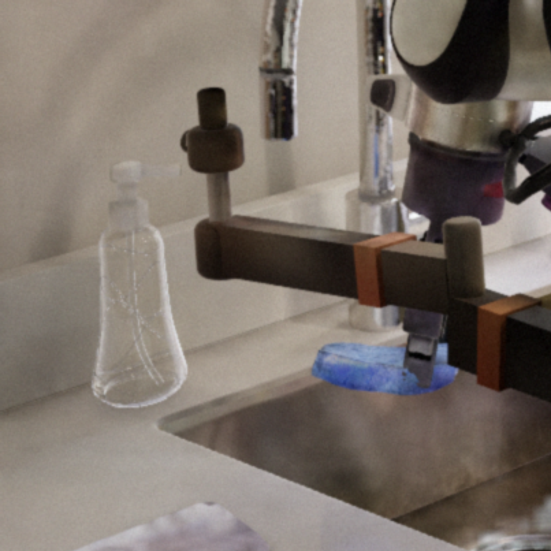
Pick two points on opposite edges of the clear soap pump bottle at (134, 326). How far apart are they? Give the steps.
Physical size ≈ 13.7 cm
Edge pixels: (125, 230), (142, 405)
Apparent size = sqrt((142 - 125)^2 + (405 - 230)^2) = 176 px
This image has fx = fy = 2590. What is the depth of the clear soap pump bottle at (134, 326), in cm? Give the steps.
Depth = focal length * physical size / apparent size = 2590 * 13.7 / 176 = 201.6 cm
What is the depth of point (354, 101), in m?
2.218
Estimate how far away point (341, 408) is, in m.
2.113
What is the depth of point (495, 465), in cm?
226.4
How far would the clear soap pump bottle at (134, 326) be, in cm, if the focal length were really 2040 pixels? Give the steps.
Depth = focal length * physical size / apparent size = 2040 * 13.7 / 176 = 158.8 cm
